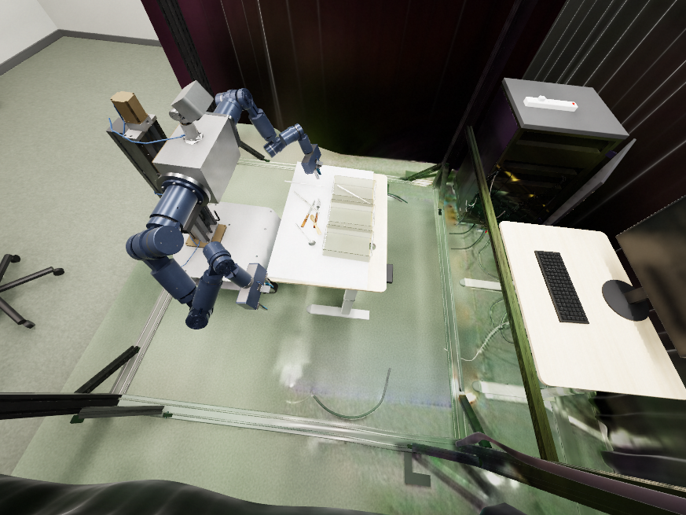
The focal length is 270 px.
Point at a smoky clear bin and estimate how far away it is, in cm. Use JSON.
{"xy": [362, 244], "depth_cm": 145.6}
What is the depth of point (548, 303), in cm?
121.8
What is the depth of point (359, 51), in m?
1.975
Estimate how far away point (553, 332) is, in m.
1.146
